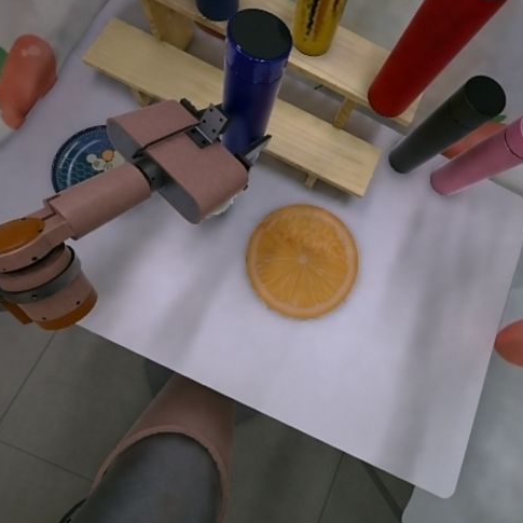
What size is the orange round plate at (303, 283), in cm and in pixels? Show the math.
Real span: about 20.8 cm
Opposite edges: (301, 204), (301, 318)
Apparent span = 318 - 204 = 114 px
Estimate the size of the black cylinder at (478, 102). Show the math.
Real span: about 6.2 cm
Opposite edges: (465, 83), (490, 120)
Apparent span = sqrt((490 - 465)^2 + (120 - 83)^2) = 45 px
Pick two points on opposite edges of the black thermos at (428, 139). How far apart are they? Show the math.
Real span: about 6.1 cm
Opposite edges: (418, 126), (439, 153)
Apparent span = sqrt((439 - 418)^2 + (153 - 126)^2) = 34 px
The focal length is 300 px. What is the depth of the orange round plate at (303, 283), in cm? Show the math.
Distance from the camera = focal length * real span / apparent span = 300 * 20.8 / 114 = 54.7 cm
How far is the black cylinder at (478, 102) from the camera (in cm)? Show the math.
Distance from the camera = focal length * real span / apparent span = 300 * 6.2 / 45 = 41.3 cm
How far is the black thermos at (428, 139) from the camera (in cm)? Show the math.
Distance from the camera = focal length * real span / apparent span = 300 * 6.1 / 34 = 53.8 cm
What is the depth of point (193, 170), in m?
0.33
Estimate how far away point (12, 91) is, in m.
0.51
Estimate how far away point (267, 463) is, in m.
1.14
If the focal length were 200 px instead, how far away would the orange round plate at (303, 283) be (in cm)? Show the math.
Distance from the camera = focal length * real span / apparent span = 200 * 20.8 / 114 = 36.5 cm
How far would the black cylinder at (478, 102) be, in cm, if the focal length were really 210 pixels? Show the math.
Distance from the camera = focal length * real span / apparent span = 210 * 6.2 / 45 = 28.9 cm
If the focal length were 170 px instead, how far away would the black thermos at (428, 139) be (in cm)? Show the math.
Distance from the camera = focal length * real span / apparent span = 170 * 6.1 / 34 = 30.5 cm
